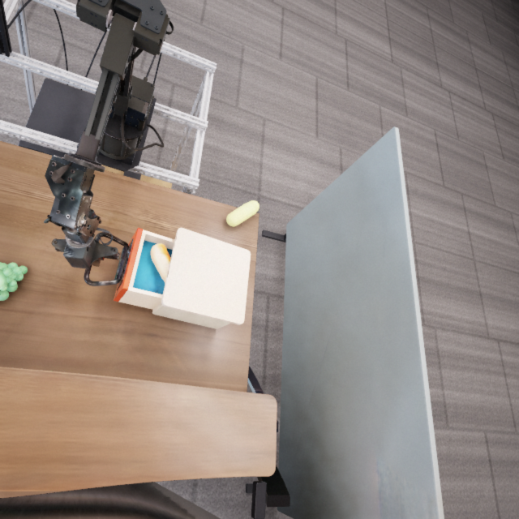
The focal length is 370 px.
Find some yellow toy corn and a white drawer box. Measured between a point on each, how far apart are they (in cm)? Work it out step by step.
Yellow toy corn: at (239, 218), depth ≈ 85.6 cm
White drawer box: at (223, 282), depth ≈ 69.7 cm
Gap in the image plane ≈ 13.8 cm
Depth gap = 85.6 - 69.7 = 15.9 cm
Distance = sqrt(gap in the image plane^2 + depth gap^2) = sqrt(13.8^2 + 15.9^2) = 21.1 cm
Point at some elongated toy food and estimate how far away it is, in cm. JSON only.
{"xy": [161, 252], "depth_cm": 67.3}
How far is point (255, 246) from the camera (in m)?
0.88
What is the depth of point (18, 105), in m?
1.51
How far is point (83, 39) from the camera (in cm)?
175.2
